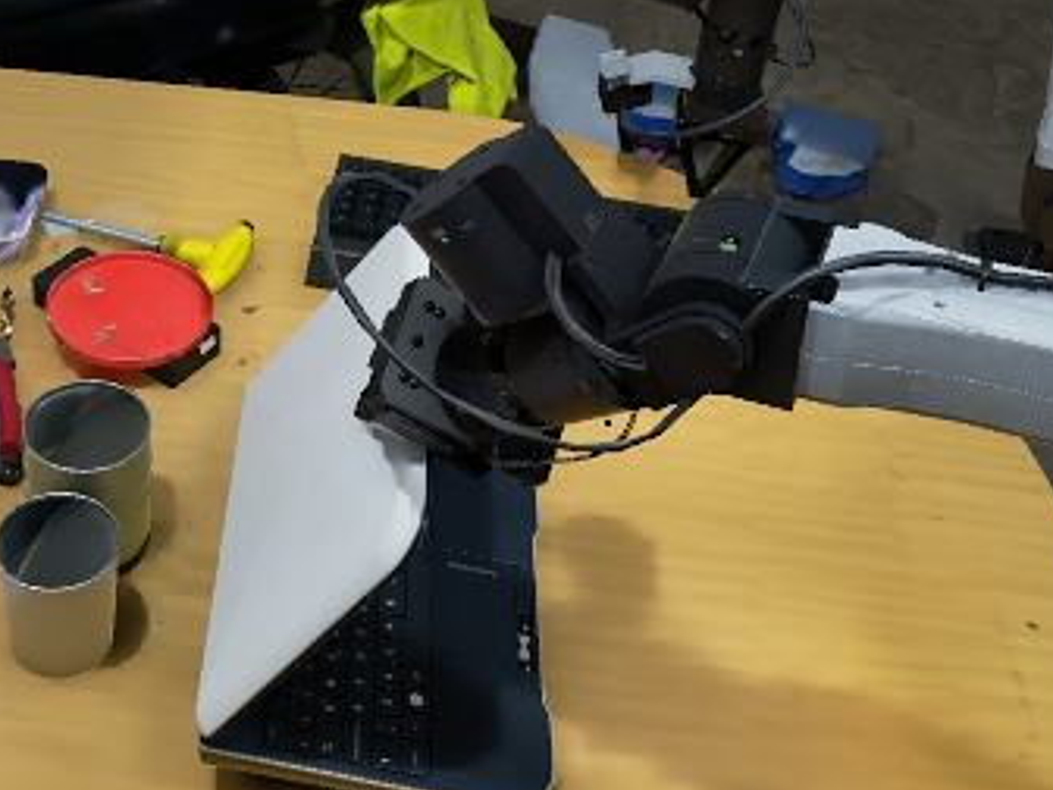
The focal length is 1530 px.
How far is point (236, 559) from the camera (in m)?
0.857
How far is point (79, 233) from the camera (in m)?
1.214
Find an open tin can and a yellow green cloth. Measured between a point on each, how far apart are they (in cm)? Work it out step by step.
Open tin can: pixel (48, 616), depth ≈ 84.8 cm
Yellow green cloth: pixel (421, 32), depth ≈ 192.0 cm
Offset across the image ≈ 52.4 cm
Depth offset = 192.0 − 84.8 = 107.2 cm
Total distance = √(offset across the image² + depth offset²) = √(52.4² + 107.2²) = 119.3 cm
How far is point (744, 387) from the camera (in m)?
0.596
